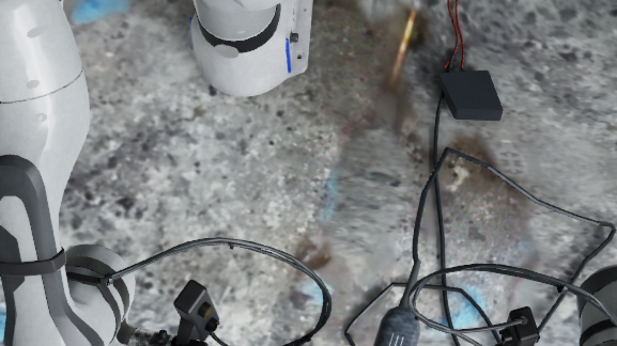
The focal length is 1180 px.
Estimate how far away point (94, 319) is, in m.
1.21
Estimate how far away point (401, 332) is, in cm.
132.0
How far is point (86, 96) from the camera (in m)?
1.17
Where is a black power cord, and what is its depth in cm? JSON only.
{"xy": [467, 157], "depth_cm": 150.5}
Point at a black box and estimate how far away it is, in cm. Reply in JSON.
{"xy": [459, 97], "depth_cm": 168.1}
